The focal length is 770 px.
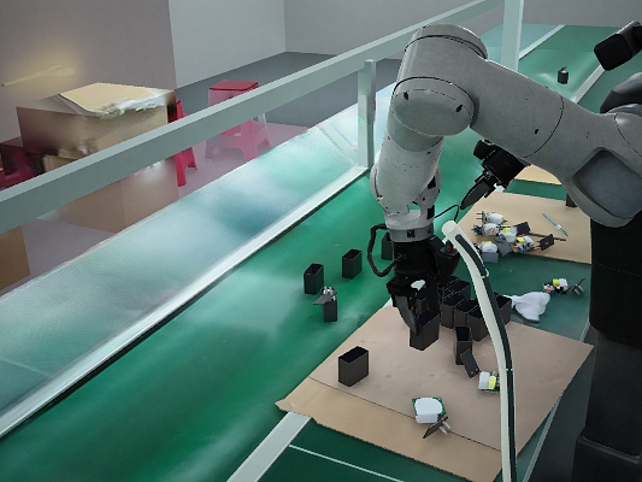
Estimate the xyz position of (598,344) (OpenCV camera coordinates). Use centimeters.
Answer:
(47.0, 17.5, 131.1)

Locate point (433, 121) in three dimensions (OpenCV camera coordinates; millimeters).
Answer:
(136, -145, 936)

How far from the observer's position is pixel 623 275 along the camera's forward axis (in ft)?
3.947

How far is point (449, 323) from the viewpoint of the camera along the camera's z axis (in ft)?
4.970

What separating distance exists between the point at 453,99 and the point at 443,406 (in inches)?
22.45

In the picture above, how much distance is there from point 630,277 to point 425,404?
0.379 metres

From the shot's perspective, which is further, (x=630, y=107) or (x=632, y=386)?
(x=632, y=386)

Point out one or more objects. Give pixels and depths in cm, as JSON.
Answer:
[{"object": "cardboard sheet", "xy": [395, 435], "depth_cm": 122.5}, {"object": "circuit board", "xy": [431, 407], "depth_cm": 125.6}, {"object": "black housing", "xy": [429, 317], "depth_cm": 135.4}]

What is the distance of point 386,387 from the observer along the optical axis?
4.406 ft

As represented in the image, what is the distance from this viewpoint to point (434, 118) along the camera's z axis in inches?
36.63

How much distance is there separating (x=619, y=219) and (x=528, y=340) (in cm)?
50.3

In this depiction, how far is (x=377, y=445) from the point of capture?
1206 mm

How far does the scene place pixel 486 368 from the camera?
1.391 metres

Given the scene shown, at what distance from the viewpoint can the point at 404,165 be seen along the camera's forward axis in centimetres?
109.2

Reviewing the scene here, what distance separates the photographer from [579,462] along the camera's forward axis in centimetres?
139.9

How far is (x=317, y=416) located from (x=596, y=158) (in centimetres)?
60.4

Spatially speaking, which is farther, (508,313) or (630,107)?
(508,313)
